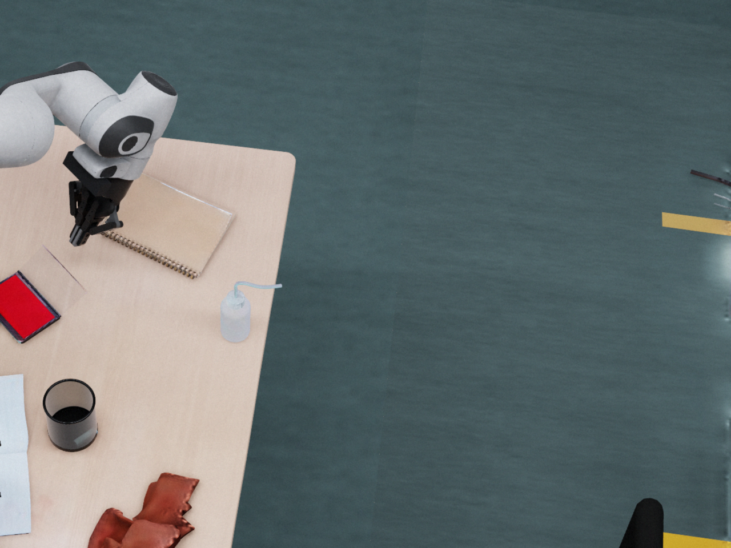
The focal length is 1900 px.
Q: The reddish-brown cloth at column 160, row 522 is how far from the camera? Report lengths in metres. Just the number.
A: 3.09
Q: Checking: how far is the translucent squeeze bottle at column 240, row 324 from my camera right now? Report lengths in metres. Just the number.
A: 3.26
Q: From this vantage point, how far off is the brown spiral notebook at column 175, row 217? Report lengths in metres. Just the number.
A: 3.44
Q: Give me the depth of the black pen holder at column 79, row 418. Report lengths in metres. Just the number.
A: 3.21
Q: Find the depth of the spot at pixel column 266, row 242. Report lengths in metres. Just the number.
A: 3.43
Q: what is distance of the spot at pixel column 164, row 487 to the camera
Report lengths in metres. Just the number.
A: 3.13
